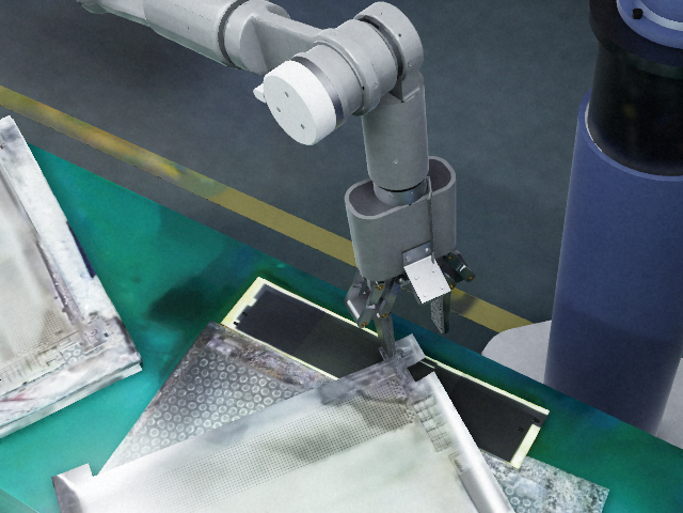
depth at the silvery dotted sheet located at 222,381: 1.020m
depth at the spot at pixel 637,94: 1.037m
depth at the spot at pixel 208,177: 2.233m
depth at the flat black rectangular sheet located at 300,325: 1.053m
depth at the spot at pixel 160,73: 2.455m
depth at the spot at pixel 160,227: 1.153m
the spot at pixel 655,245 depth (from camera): 1.173m
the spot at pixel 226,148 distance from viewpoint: 2.286m
